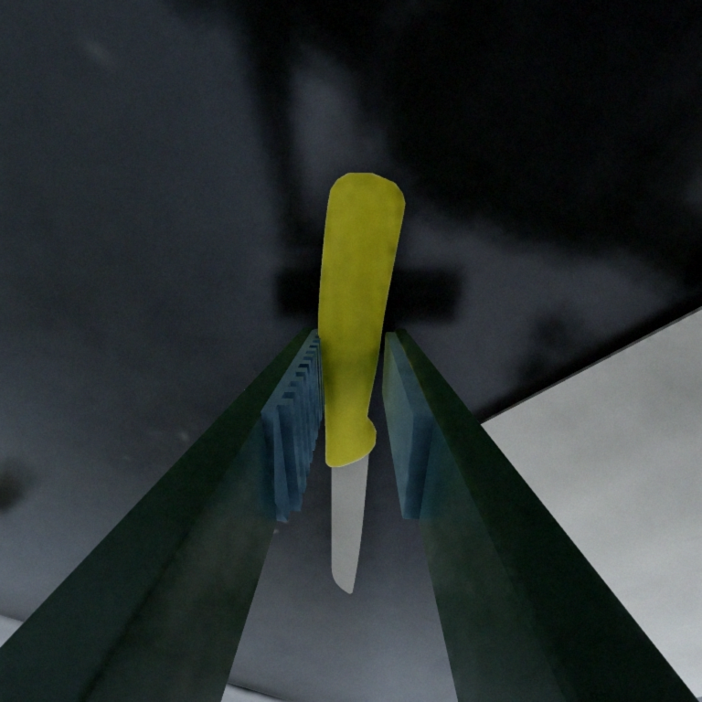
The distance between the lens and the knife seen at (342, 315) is 6.8 cm.
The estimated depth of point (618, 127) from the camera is 7.3 cm.
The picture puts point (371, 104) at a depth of 7.4 cm.
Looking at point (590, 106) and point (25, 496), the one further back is point (25, 496).
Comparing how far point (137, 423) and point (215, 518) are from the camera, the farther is point (137, 423).
